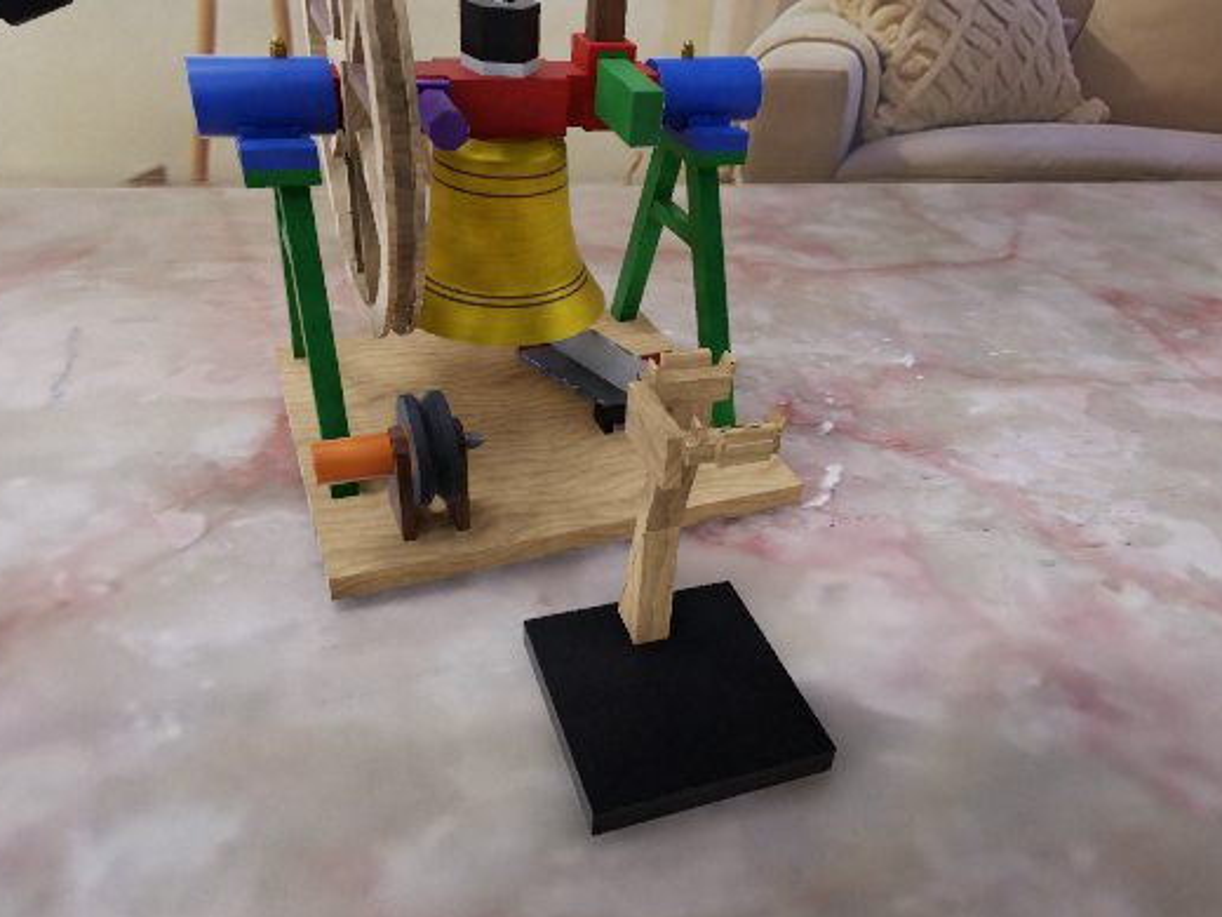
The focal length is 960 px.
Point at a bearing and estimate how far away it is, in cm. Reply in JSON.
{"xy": [713, 85], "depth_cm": 39.5}
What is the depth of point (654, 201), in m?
0.448
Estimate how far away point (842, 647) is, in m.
0.338
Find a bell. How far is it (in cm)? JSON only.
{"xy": [482, 191], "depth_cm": 36.9}
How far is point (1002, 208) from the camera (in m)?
0.790
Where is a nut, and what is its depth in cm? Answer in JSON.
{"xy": [499, 24], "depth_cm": 34.7}
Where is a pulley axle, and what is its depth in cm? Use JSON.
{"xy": [360, 459], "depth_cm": 32.2}
